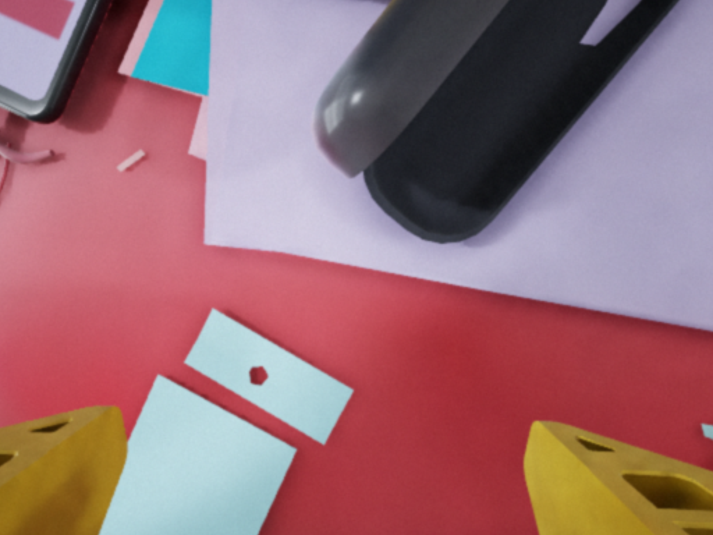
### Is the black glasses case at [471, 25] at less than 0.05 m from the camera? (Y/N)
N

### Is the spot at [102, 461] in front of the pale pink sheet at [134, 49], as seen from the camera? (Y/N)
Y

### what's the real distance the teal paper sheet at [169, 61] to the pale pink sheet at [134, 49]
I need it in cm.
Somewhere around 1.5 cm.

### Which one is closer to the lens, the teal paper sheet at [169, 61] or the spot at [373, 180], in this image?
The spot at [373, 180], I think.

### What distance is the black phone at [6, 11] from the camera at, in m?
Roughly 0.160 m from the viewpoint.

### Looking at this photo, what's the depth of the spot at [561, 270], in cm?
Approximately 15.2 cm.

